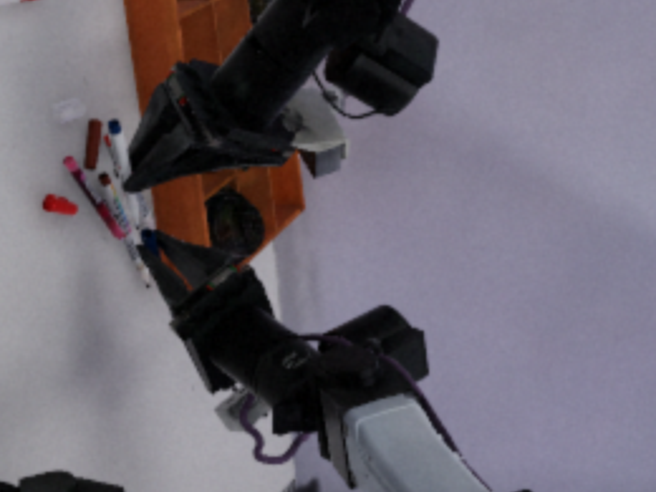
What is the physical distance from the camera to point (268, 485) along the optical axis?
6.020ft

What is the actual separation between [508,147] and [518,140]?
1.3 cm

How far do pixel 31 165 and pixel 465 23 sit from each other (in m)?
0.589

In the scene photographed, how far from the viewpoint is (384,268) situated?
6.113 ft

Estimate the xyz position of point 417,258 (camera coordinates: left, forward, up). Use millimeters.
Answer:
(-95, 1848, -13)

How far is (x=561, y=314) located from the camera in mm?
1814

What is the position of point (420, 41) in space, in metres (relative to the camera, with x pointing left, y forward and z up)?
(-0.067, 1.257, 0.149)

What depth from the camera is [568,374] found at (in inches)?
71.96

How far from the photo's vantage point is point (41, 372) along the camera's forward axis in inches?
53.55

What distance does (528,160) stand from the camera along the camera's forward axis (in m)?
1.784

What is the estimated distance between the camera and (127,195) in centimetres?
131.7

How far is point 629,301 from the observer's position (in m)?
1.788

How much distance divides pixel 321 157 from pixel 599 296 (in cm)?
55.1

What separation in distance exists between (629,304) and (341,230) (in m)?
0.311

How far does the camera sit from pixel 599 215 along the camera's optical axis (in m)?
1.775

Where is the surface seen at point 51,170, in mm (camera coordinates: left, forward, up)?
(224, 1377, 61)
